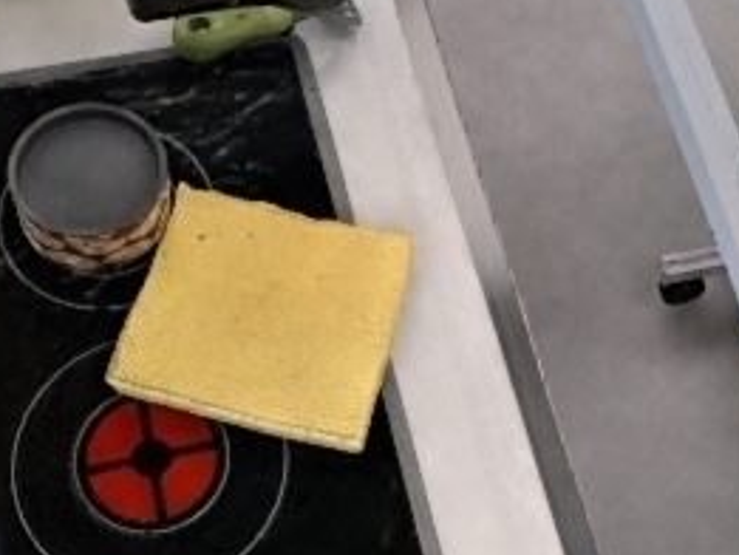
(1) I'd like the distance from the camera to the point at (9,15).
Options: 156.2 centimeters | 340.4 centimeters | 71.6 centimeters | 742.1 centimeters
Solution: 71.6 centimeters
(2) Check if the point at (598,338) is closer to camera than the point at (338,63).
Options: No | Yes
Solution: No
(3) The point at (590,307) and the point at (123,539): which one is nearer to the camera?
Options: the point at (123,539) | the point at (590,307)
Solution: the point at (123,539)
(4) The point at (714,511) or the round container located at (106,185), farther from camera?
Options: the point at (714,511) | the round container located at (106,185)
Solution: the point at (714,511)
